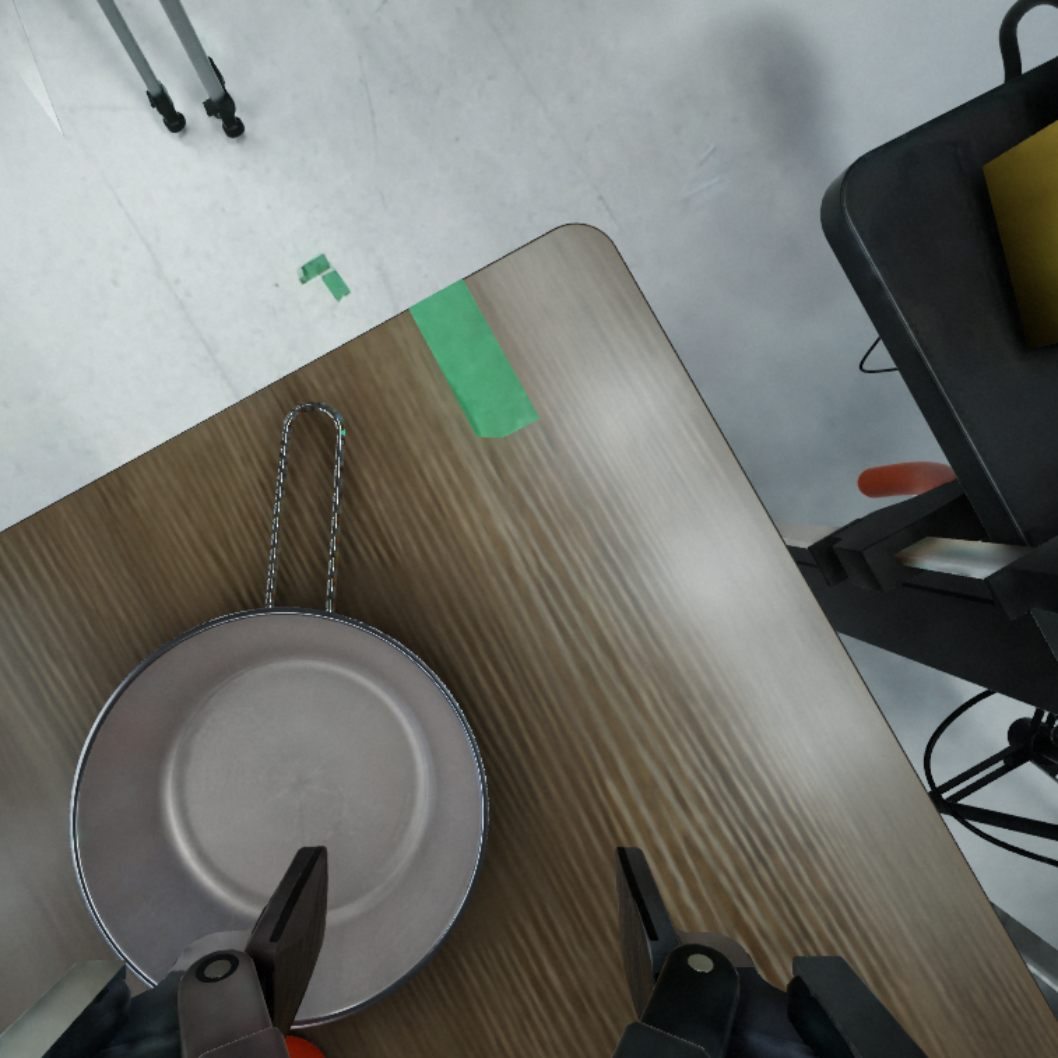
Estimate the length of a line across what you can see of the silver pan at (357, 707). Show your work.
Real span ~ 12.7 cm
Edge pixels: (160, 647), (485, 852)
Span in the image = sqrt((485 - 160)**2 + (852 - 647)**2) = 384 px
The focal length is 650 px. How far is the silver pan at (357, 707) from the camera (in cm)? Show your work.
Distance from the camera = focal length * real span / span in the image = 650 * 12.7 / 384 = 21.5 cm
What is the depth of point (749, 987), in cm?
11.1
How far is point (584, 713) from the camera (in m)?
0.240
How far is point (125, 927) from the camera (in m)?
0.212
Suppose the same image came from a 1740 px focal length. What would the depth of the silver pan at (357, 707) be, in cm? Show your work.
Distance from the camera = focal length * real span / span in the image = 1740 * 12.7 / 384 = 57.5 cm
